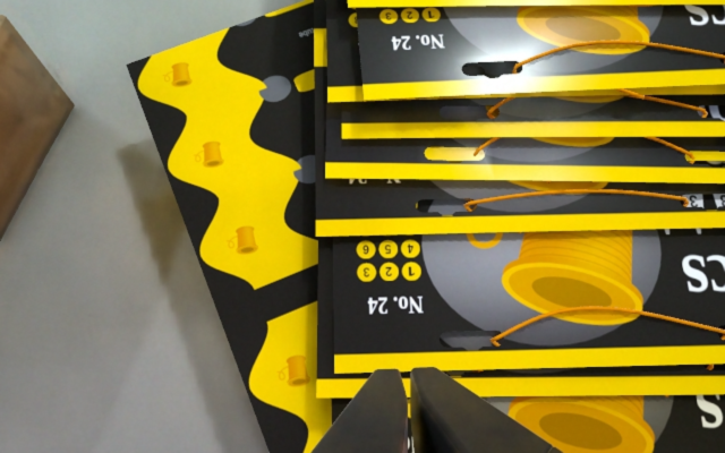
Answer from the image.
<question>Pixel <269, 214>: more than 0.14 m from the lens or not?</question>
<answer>yes</answer>
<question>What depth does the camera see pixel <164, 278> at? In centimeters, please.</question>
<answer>34.3 cm</answer>
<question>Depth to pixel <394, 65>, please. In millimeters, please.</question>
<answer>288 mm</answer>
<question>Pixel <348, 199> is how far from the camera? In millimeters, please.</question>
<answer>291 mm</answer>
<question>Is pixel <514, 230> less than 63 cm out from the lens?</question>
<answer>yes</answer>
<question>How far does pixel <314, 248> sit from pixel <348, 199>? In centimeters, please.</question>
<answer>3.0 cm</answer>
